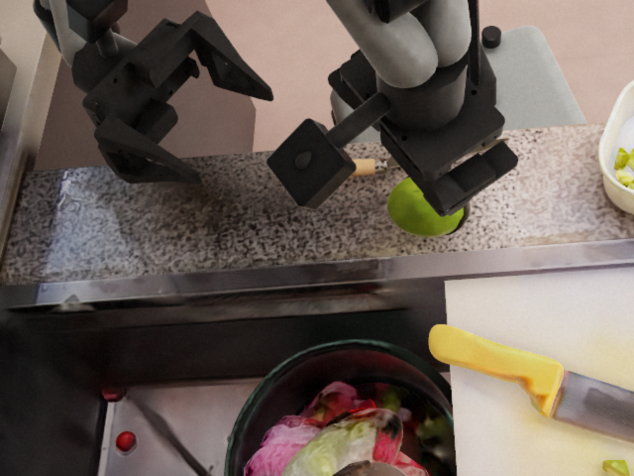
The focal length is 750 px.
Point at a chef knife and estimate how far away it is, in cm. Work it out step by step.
Pixel: (631, 409)
Edge pixels: (584, 430), (602, 380)
Apparent size = √((602 − 584)² + (430 − 380)²) = 53 px
True size ≈ 4.3 cm
Distance = focal length × true size / apparent size = 750 × 4.3 / 53 = 60.8 cm
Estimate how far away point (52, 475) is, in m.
0.77
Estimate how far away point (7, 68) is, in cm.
80.4
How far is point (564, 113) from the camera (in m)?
1.45
